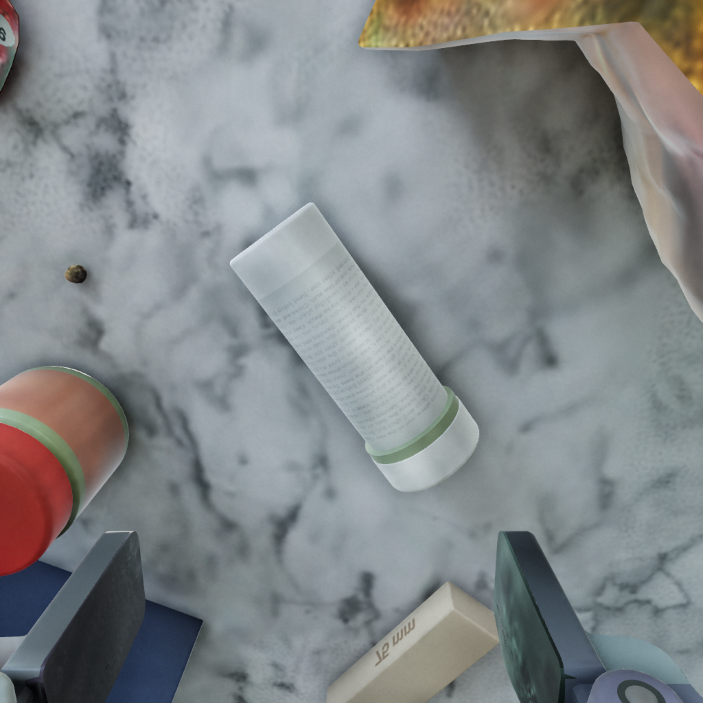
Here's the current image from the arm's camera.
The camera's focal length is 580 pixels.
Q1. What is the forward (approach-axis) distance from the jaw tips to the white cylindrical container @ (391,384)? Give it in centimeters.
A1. 4.0 cm

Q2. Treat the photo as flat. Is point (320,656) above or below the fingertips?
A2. below

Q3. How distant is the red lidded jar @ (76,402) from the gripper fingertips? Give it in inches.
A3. 3.8 in

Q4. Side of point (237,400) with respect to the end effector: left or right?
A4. left

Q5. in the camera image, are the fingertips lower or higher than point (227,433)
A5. lower

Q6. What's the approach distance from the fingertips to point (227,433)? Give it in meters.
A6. 0.074 m

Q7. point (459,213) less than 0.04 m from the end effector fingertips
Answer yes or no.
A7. no

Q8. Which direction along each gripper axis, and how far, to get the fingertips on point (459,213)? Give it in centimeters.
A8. 4.0 cm to the right, 7.0 cm up and 6.5 cm forward

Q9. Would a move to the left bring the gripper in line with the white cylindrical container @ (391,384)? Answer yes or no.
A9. no

